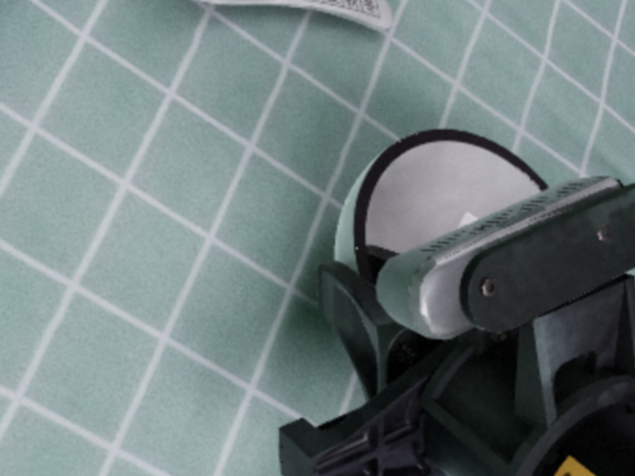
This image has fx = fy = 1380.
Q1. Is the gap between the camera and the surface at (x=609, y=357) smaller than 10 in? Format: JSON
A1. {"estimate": false}

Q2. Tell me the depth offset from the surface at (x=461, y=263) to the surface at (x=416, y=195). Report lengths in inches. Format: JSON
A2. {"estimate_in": 7.6}

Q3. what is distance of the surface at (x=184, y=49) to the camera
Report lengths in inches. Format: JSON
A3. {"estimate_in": 22.2}

